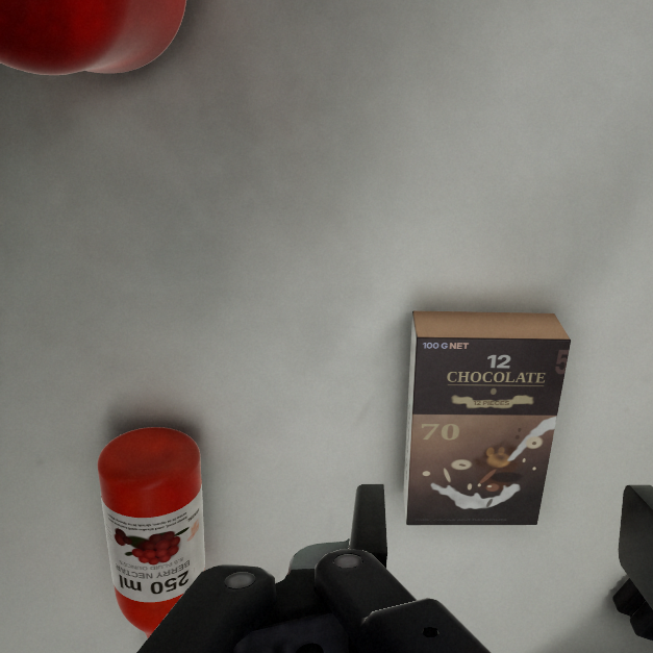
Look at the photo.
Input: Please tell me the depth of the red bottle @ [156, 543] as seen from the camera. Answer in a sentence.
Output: The photo places the red bottle @ [156, 543] at a depth of 21.3 cm.
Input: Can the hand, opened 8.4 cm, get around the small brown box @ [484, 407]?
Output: yes
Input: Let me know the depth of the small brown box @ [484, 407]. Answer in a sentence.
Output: The camera sees the small brown box @ [484, 407] at a depth of 20.6 cm.
